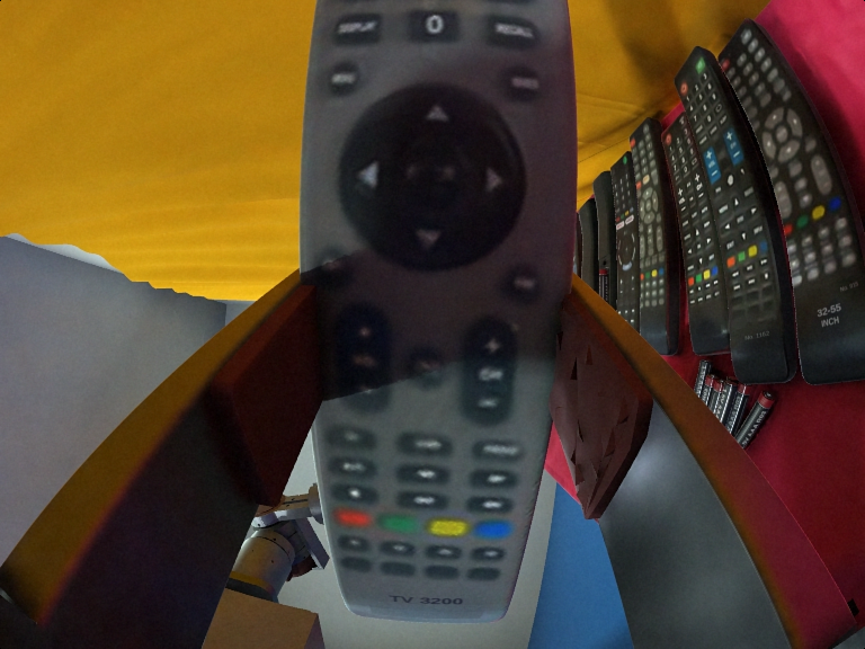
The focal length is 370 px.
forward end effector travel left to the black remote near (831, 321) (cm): 2.2
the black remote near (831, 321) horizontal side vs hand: right
